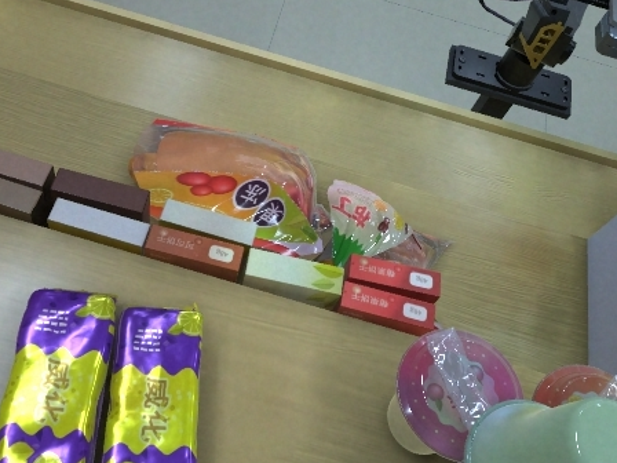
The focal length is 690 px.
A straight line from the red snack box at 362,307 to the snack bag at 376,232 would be 0.156 metres long.
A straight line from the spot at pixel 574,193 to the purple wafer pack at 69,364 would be 0.847 metres long.
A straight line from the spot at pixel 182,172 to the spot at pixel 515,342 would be 0.402 metres long.
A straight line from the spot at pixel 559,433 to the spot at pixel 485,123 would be 0.776 metres long.
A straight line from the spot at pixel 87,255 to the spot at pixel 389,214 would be 0.314 metres long.
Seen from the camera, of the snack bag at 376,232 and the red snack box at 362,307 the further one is the snack bag.
